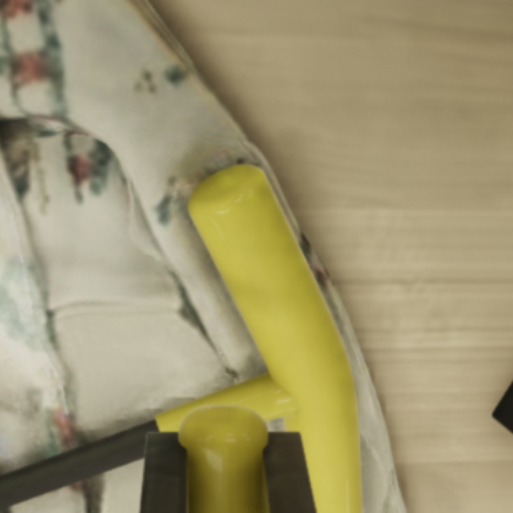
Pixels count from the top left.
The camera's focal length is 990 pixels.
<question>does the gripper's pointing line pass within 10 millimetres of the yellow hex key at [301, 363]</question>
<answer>Nope.</answer>
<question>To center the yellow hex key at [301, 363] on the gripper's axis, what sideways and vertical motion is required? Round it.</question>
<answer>Right 2 centimetres, down 1 centimetre.</answer>
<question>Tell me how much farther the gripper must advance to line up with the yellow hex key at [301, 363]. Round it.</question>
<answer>8 centimetres.</answer>
